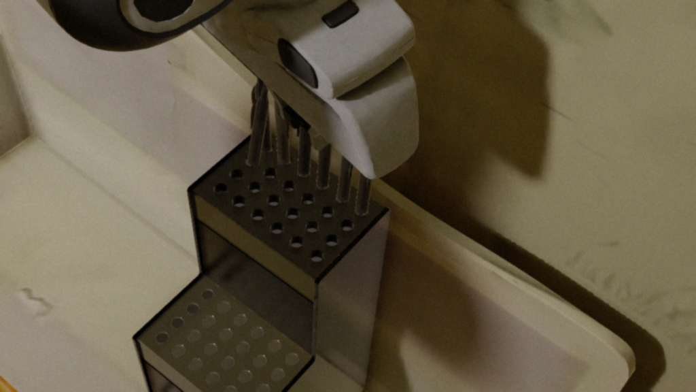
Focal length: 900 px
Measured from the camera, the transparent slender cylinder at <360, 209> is 72.6cm away.
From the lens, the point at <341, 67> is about 48.1cm away.
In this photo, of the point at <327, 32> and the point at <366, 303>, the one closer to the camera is the point at <327, 32>.
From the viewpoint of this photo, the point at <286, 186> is 75.3cm away.
